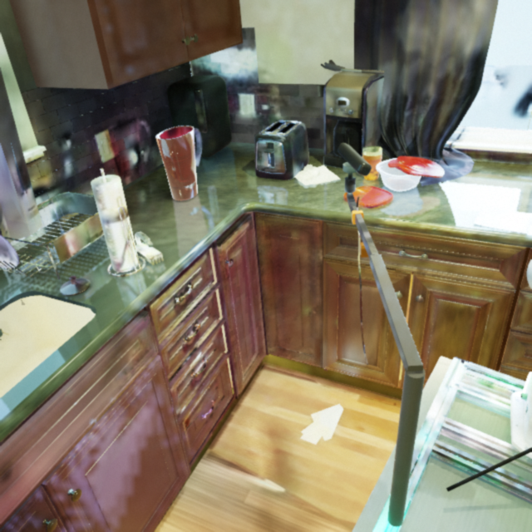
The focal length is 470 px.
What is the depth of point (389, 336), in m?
1.881
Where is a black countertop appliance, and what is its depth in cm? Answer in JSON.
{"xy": [190, 100], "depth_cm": 212.0}
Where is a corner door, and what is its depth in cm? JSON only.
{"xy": [242, 244], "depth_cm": 183.1}
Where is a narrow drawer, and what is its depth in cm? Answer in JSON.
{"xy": [175, 303], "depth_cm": 153.7}
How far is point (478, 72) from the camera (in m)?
1.816
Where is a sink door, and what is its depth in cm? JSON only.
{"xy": [136, 493], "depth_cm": 144.5}
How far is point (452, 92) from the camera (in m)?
1.851
